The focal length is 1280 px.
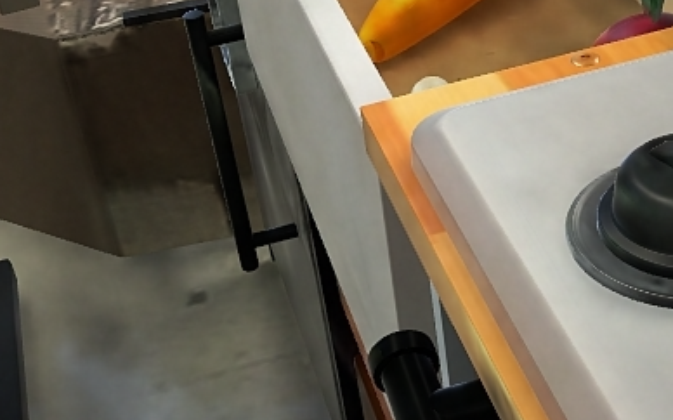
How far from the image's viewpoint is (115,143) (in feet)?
3.79

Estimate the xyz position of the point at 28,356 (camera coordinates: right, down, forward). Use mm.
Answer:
(-273, 130, 1131)

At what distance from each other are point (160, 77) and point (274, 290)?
218 mm

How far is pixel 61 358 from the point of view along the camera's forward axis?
112.3 centimetres

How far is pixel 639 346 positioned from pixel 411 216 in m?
0.08

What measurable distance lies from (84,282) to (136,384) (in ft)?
0.54

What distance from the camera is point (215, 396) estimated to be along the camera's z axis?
1.06 meters

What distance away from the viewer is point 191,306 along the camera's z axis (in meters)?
1.16

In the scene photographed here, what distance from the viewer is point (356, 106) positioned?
14.45 inches

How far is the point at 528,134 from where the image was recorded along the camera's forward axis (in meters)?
0.30

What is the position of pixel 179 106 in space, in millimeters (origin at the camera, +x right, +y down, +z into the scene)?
(-141, -93, 1144)

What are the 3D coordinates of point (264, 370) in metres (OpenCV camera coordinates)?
(-0.060, 0.134, 1.076)

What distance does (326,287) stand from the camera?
2.578 ft

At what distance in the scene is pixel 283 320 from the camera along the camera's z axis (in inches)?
44.27

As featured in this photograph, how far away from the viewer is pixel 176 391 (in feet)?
3.51
